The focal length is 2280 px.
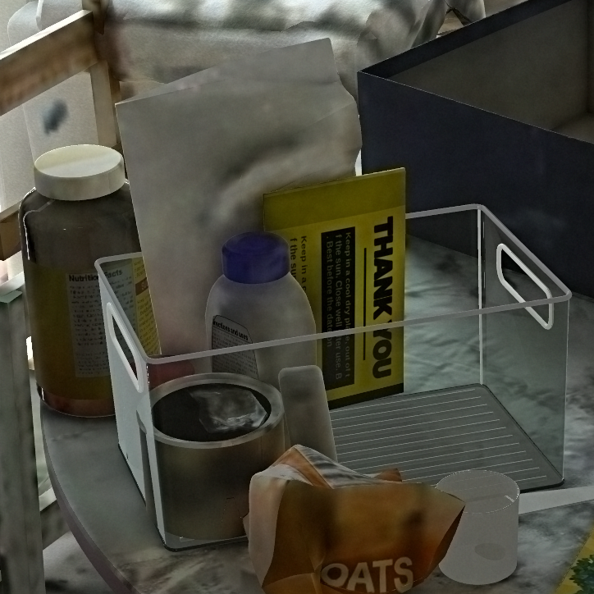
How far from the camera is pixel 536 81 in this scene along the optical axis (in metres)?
1.789

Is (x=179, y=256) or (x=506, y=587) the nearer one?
(x=506, y=587)

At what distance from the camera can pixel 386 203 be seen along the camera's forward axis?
53.88 inches

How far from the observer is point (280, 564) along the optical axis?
116.8 cm

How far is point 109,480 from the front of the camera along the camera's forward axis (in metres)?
1.357

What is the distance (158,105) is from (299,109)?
8.1 cm

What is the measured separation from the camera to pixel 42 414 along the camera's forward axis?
1436 mm

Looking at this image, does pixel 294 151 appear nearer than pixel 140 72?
Yes

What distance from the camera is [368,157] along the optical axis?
1.656 meters

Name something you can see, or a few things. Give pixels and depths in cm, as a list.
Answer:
- snack bag [336,546]: 118.9 cm
- small translucent scoop [498,507]: 126.0 cm

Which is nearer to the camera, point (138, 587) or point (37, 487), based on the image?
point (138, 587)

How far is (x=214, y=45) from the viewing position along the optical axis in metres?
2.543

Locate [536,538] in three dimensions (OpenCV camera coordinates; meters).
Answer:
(0.134, 0.136, 1.278)

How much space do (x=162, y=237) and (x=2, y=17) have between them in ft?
5.391

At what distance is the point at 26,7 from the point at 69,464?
1.576 meters

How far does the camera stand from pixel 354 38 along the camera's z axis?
247.6 cm

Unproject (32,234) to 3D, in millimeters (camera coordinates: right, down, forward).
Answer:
(-160, -38, 1380)

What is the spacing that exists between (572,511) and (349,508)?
0.177m
